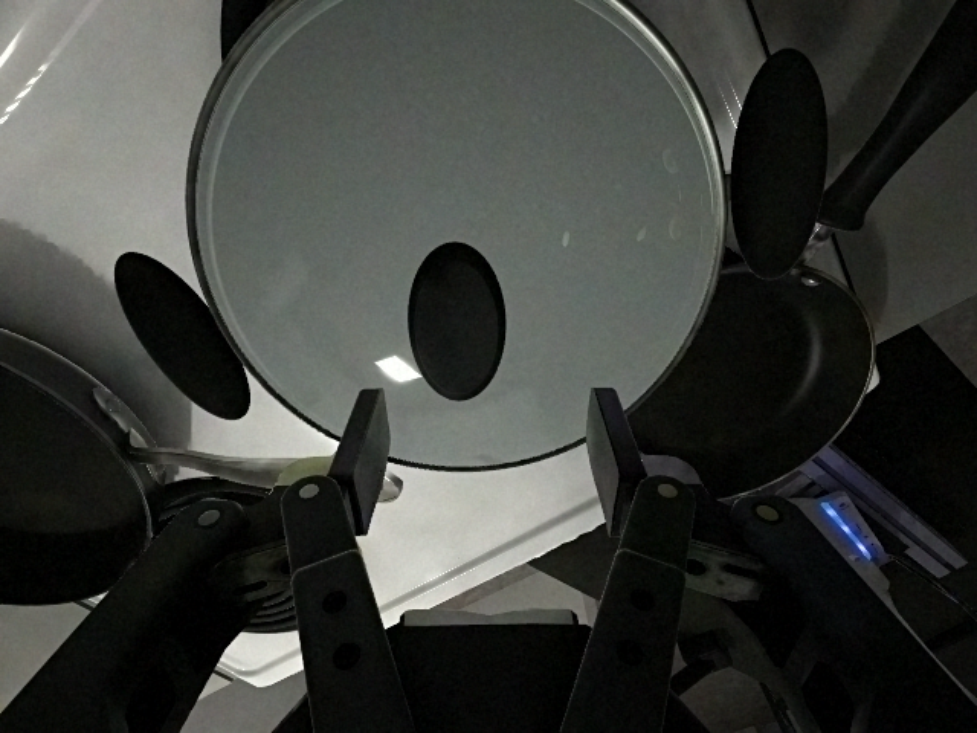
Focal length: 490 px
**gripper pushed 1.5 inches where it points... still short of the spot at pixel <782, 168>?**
yes

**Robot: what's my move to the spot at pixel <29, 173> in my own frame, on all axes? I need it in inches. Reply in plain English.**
The displacement from the fingertips to the spot at pixel <29, 173> in the end-effector frame is 11.3 inches left, 1.3 inches up and 7.9 inches forward.

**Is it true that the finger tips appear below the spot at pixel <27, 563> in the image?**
No.

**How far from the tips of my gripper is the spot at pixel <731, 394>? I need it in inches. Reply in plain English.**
The spot at pixel <731, 394> lies roughly 12.0 inches from the fingertips.

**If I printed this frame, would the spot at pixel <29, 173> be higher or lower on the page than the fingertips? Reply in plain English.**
The spot at pixel <29, 173> is higher in the frame.

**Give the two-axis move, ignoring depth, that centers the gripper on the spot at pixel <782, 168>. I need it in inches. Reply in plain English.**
Centering the claw on the spot at pixel <782, 168> means moving it 4.8 inches right and 2.1 inches up.

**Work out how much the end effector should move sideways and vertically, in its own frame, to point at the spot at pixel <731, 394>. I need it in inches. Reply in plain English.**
The in-plane displacement from the gripper axis to the spot at pixel <731, 394> amounts to 7.6 inches right and 5.2 inches down.

